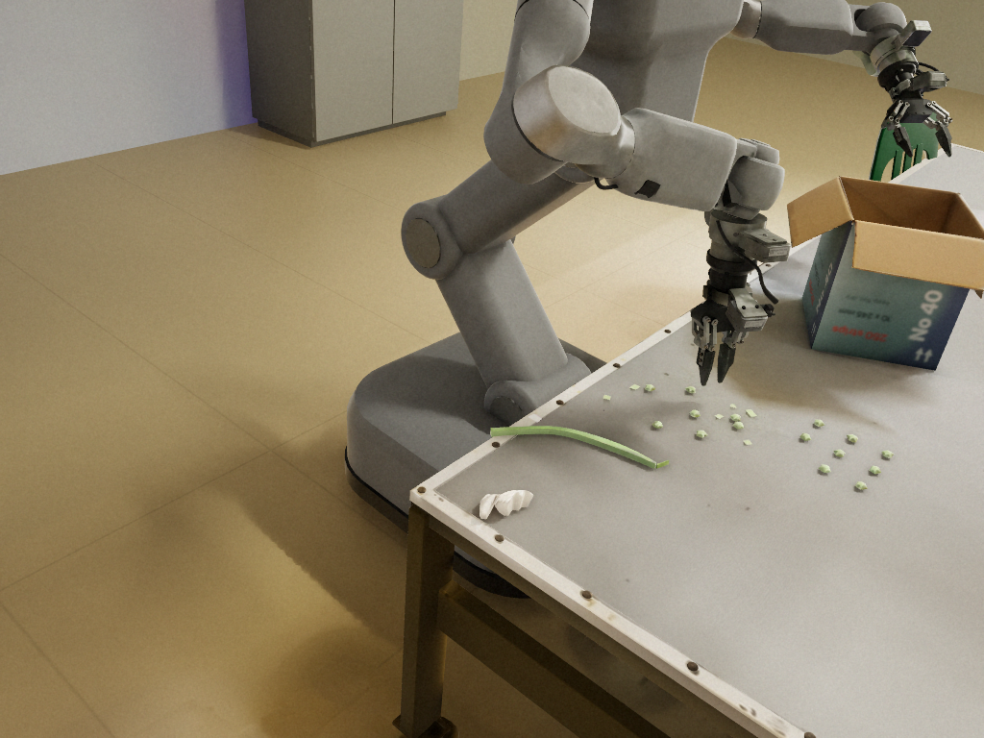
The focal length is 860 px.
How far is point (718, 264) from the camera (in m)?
1.16
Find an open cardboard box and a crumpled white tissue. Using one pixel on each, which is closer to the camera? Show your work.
Open cardboard box: at (895, 262), depth ≈ 127.8 cm
Crumpled white tissue: at (503, 504), depth ≈ 102.7 cm
Depths: 102.7 < 127.8
Closer: crumpled white tissue
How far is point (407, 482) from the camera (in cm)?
164.5
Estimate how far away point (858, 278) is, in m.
1.37
